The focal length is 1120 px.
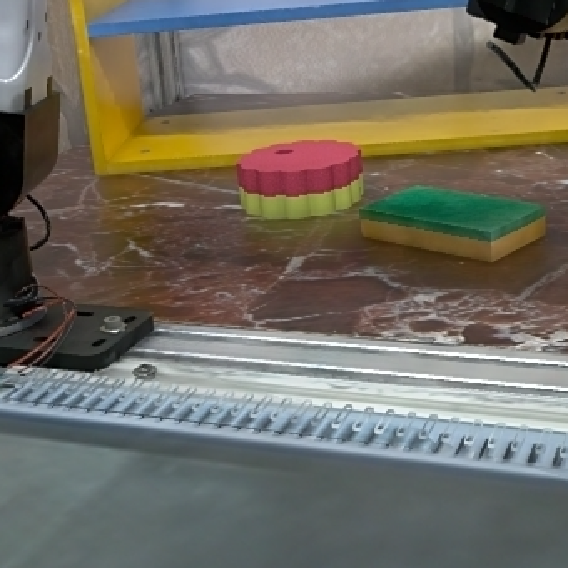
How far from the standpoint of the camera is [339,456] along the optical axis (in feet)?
1.715

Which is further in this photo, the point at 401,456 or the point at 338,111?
the point at 338,111

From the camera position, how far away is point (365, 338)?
65.4 cm

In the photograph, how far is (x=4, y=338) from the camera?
0.668 m

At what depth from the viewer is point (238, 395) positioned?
0.594m

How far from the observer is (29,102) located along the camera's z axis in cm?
62.6

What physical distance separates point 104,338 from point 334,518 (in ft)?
0.751

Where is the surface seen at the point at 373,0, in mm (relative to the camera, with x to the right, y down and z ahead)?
(80, -254, 996)

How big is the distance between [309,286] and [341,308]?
0.154 ft

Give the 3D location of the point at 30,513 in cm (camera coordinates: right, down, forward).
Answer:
(-11.1, 10.1, 50.2)

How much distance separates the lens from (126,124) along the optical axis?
1.160 metres

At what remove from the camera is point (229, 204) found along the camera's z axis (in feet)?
3.084

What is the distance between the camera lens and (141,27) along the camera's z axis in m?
1.017

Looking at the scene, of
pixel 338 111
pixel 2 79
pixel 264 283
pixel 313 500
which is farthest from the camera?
pixel 338 111

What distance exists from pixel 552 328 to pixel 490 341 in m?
0.039

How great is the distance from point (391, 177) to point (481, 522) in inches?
21.47
